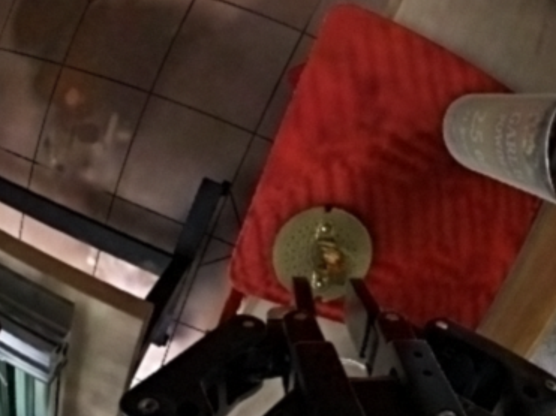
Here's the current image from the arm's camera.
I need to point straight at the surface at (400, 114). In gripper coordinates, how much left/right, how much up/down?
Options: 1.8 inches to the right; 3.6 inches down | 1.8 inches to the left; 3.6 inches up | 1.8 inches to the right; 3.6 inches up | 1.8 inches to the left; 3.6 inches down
1.8 inches to the right; 3.6 inches up
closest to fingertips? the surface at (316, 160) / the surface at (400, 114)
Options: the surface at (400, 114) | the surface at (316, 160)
the surface at (316, 160)
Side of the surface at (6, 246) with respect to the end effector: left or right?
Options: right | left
left
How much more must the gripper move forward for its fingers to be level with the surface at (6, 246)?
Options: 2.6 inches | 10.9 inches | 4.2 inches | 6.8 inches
4.2 inches
